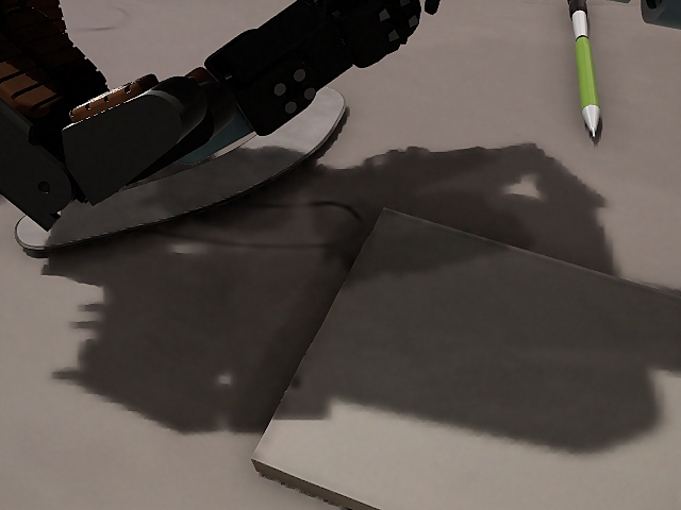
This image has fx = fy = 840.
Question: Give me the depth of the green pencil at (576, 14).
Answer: Roughly 410 mm.

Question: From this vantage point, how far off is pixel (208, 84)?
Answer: Roughly 194 mm.

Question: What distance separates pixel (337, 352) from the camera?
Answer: Roughly 227 mm.

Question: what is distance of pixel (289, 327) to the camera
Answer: Roughly 239 mm.

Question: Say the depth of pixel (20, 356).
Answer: Roughly 221 mm.

